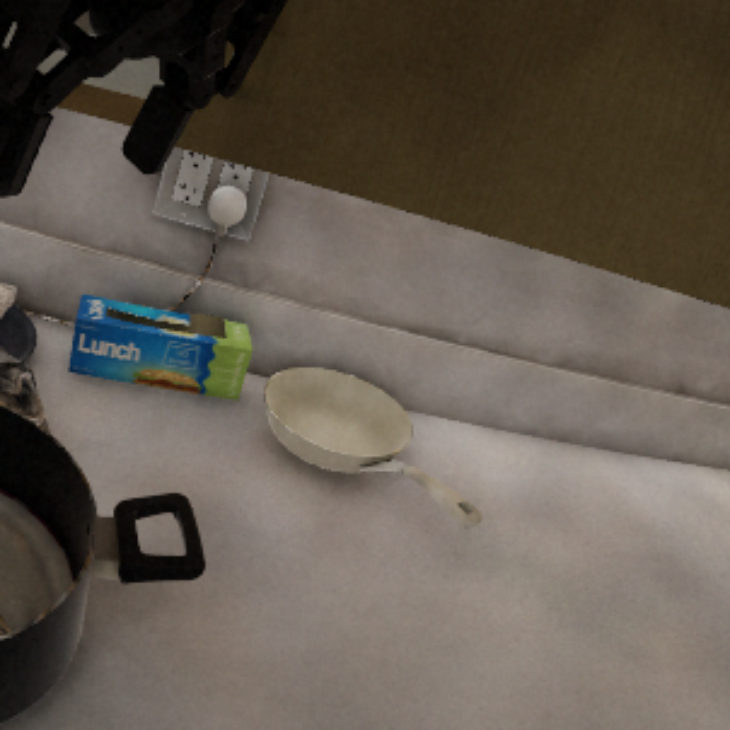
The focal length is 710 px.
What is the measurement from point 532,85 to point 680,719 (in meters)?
0.540

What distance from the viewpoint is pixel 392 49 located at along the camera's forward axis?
373 mm

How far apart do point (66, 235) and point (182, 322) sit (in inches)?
6.88

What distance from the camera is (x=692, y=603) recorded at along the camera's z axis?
69.9cm

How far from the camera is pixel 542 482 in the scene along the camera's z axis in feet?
2.764

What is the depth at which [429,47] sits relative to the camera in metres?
0.374

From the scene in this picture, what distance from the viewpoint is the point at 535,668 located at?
56.4 cm

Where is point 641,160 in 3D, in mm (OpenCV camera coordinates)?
(180, -125, 417)

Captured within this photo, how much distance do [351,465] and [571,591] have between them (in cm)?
25.8

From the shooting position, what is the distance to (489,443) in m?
0.889

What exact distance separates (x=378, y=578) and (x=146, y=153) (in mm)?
438

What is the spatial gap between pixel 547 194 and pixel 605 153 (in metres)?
0.046

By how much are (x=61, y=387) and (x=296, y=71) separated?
0.464m

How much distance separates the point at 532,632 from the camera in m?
0.605

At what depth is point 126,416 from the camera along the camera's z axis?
69.3cm

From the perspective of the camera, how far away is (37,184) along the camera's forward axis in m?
0.727

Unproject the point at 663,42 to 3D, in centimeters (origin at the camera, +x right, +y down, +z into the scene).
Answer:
(19.1, -19.3, 38.2)

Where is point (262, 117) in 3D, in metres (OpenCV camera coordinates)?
(-0.059, -0.142, 0.385)
